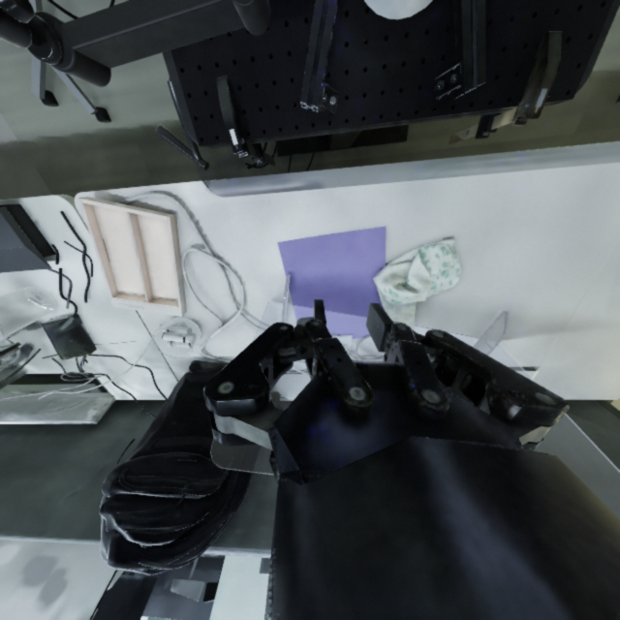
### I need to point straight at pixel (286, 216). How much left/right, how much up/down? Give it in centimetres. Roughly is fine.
Left 8 centimeters; up 6 centimeters.

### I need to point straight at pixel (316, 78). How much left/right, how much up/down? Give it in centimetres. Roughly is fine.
Left 2 centimeters; up 26 centimeters.

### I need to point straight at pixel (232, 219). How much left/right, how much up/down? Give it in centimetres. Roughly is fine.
Left 21 centimeters; up 6 centimeters.

